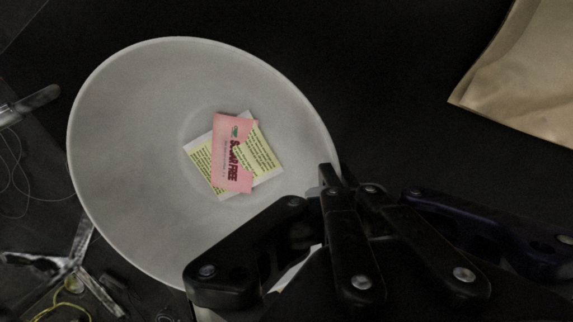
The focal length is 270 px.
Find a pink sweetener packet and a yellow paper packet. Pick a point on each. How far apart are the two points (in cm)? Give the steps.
Pink sweetener packet: pixel (223, 178), depth ≈ 22.0 cm
Yellow paper packet: pixel (257, 160), depth ≈ 21.2 cm
Difference across the image ≈ 3.2 cm
Depth difference = 22.0 - 21.2 = 0.8 cm
Straight-line distance = √(difference across the image² + depth difference²) = √(3.2² + 0.8²) = 3.3 cm
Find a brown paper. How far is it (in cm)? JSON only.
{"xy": [508, 38], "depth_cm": 18.2}
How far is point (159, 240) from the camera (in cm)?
21.4
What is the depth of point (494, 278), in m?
0.08
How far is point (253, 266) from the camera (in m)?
0.08
